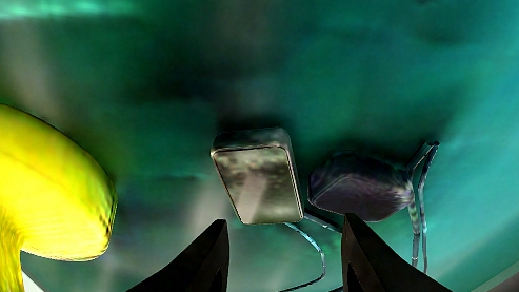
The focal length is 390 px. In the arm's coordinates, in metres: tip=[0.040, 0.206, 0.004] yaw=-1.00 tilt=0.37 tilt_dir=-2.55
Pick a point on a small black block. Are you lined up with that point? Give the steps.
Small black block: pixel (342, 192)
Going straight down, the gripper lands at: (285, 175)
Offset right in the picture: about 0.020 m
Offset up in the picture: about -0.010 m
Picture right, in the arm's axes = (cos(yaw), sin(yaw)) = (cos(-1.00), sin(-1.00)) = (0.540, -0.841)
Picture up, in the arm's axes = (-sin(yaw), cos(yaw)) = (0.841, 0.540)
Move = offset right * picture right + offset up * picture up = 0.020 * (0.540, -0.841) + (-0.010) * (0.841, 0.540) = (0.002, -0.022) m
Target = tip + move = (0.040, 0.206) + (0.002, -0.022) = (0.042, 0.184) m
Length of the move = sqrt(0.002^2 + (-0.022)^2) = 0.022 m
Lined up (within 0.02 m)? 0.022 >= 0.02, so no
